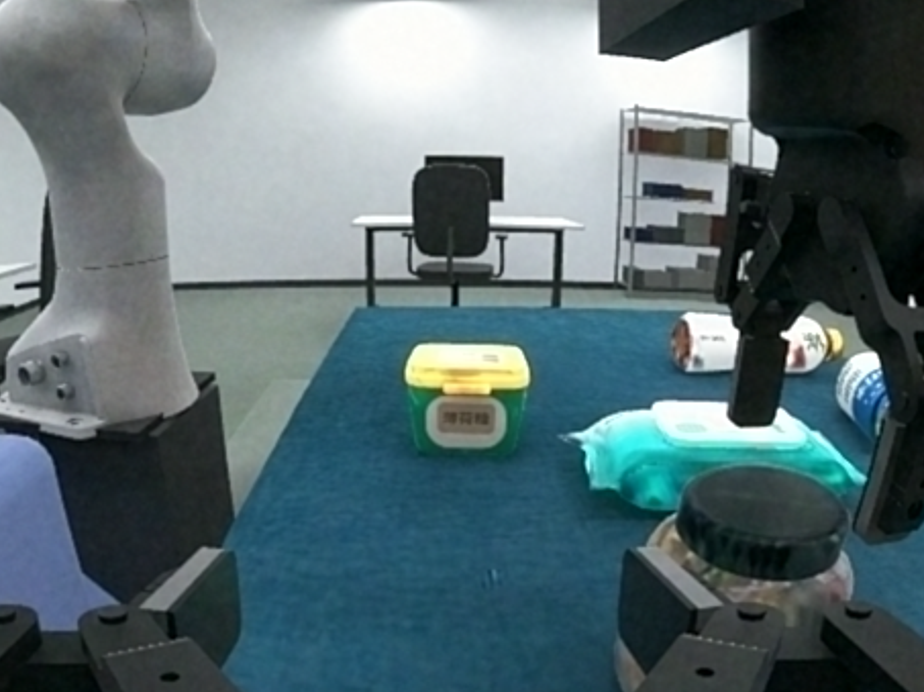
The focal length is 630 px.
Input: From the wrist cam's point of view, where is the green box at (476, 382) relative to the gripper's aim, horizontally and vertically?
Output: 1.5 inches right / 1.0 inches up
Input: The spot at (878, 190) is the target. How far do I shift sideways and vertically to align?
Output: 4.9 inches right / 3.9 inches up
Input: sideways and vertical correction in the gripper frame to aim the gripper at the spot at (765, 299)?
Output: 4.9 inches right / 2.8 inches up
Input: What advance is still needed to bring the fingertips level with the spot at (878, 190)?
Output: 0.2 inches
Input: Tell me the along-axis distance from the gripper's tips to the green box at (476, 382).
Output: 12.1 inches
